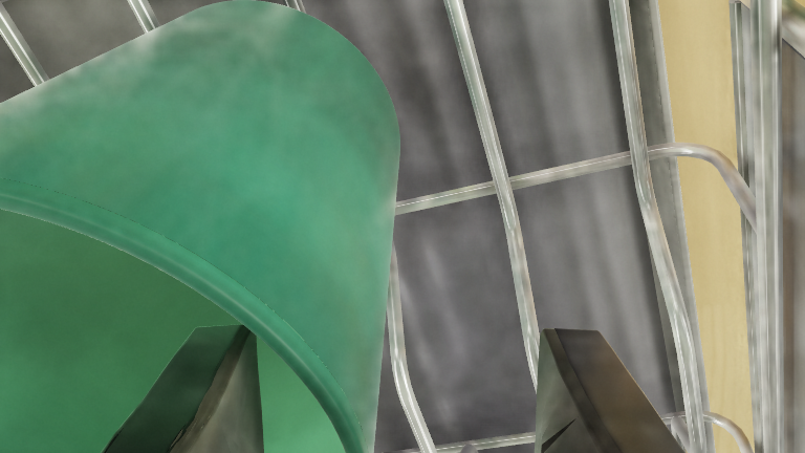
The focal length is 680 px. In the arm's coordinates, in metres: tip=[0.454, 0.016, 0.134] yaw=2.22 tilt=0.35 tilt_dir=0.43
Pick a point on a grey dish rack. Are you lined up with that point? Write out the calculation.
Grey dish rack: pixel (779, 175)
Going straight down, the gripper lands at: (431, 88)
Error right in the image ≈ 0.059 m
Error up in the image ≈ 0.009 m, ignoring height (the point only appears below the landing spot because of the viewpoint)
Image right, in the arm's axes = (cos(yaw), sin(yaw)) = (cos(2.22), sin(2.22)) = (-0.605, 0.797)
Image up, in the arm's axes = (-sin(yaw), cos(yaw)) = (-0.797, -0.605)
Move = error right * image right + error up * image up = 0.059 * (-0.605, 0.797) + 0.009 * (-0.797, -0.605) = (-0.043, 0.042) m
New position = tip + move = (0.454, 0.016) + (-0.043, 0.042) = (0.411, 0.058) m
Distance to move = sqrt((-0.043)^2 + 0.042^2) = 0.060 m
Lined up (within 0.02 m)? 0.060 >= 0.02, so no
